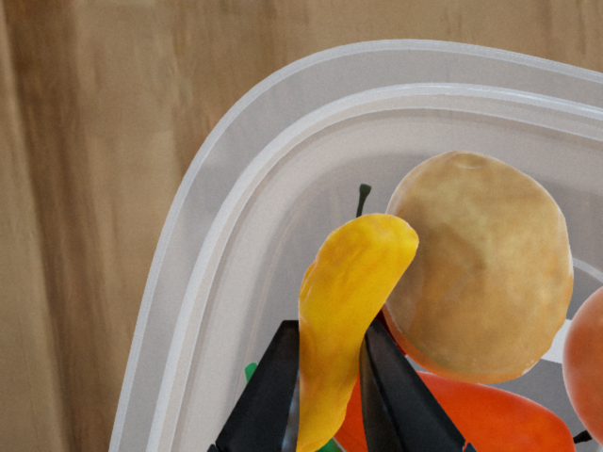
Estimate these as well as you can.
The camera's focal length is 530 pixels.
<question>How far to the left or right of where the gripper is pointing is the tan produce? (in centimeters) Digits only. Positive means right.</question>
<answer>+2.8</answer>
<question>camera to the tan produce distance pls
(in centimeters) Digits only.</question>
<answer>11.5</answer>
